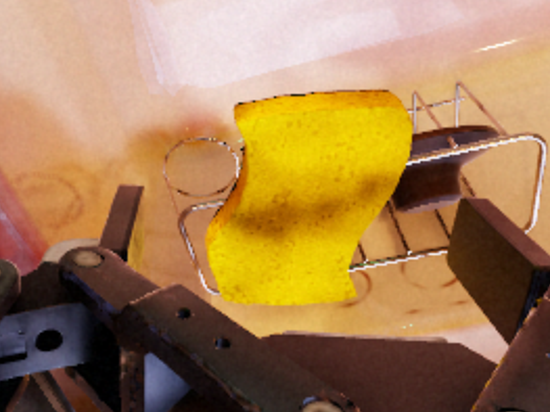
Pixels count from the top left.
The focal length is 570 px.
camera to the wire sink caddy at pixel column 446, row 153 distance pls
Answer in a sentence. I'd estimate 27.3 centimeters.
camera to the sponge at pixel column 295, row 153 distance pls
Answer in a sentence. I'd estimate 24.0 centimeters.
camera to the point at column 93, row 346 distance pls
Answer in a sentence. I'd estimate 11.3 centimeters.
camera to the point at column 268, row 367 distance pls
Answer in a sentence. I'd estimate 8.4 centimeters.
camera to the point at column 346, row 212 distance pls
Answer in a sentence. I'd estimate 26.8 centimeters.
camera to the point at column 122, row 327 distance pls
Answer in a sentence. I'd estimate 9.6 centimeters.
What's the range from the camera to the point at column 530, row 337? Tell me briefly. About 9.9 centimeters from the camera.
